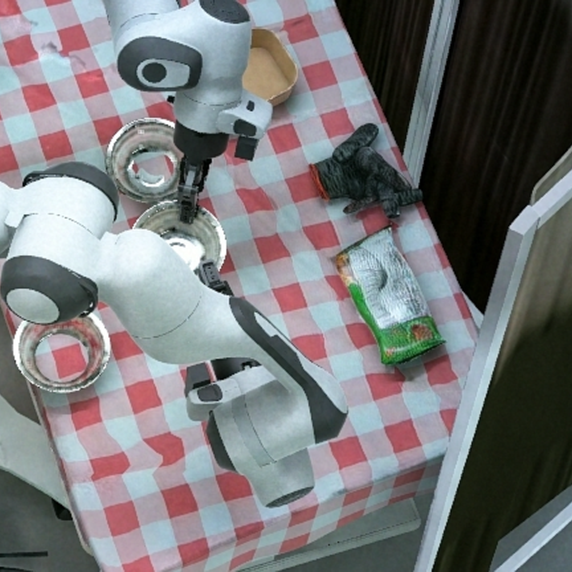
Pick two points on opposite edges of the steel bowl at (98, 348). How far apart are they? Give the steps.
Actual span ≈ 13.1 cm
Opposite edges: (14, 360), (109, 349)
Apparent span = √((109 − 14)² + (360 − 349)²) = 96 px
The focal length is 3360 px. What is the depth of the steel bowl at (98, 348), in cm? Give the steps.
Distance = focal length × actual span / apparent span = 3360 × 13.1 / 96 = 458.5 cm
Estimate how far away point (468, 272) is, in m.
5.27
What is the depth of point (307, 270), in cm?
471.3
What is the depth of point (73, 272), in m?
4.05
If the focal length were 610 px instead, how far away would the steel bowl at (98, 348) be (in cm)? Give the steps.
Distance = focal length × actual span / apparent span = 610 × 13.1 / 96 = 83.2 cm
